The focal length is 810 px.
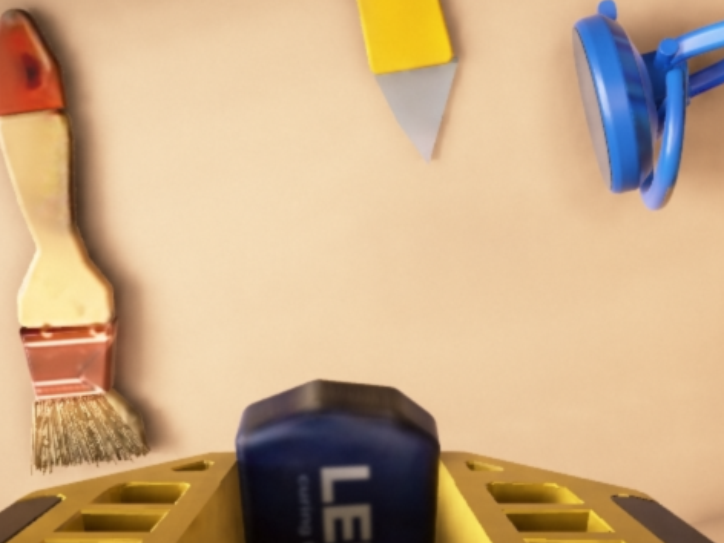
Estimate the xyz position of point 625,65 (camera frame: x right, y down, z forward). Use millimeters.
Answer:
(76, -59, 237)

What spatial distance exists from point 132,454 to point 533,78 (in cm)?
21.8

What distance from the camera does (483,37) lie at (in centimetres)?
28.3

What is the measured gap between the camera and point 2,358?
0.319 metres

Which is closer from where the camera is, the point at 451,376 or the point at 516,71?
the point at 516,71

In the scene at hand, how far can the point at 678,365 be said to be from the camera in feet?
1.084

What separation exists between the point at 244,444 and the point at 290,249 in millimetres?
185

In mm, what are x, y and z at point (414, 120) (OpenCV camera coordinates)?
(19, -54, 290)

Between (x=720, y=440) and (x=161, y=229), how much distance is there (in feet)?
0.805

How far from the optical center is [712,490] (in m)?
0.352

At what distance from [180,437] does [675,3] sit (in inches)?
9.79

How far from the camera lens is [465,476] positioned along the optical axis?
0.388 ft

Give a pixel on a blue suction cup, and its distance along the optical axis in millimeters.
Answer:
(609, 68), 237 millimeters

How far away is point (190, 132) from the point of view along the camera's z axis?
0.955ft

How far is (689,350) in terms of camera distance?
32.8 centimetres

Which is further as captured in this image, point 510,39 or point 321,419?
point 510,39

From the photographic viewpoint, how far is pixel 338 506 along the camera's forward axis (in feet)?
0.426

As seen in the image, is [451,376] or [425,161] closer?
[425,161]

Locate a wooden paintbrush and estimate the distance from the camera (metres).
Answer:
(65, 286), 0.298 metres
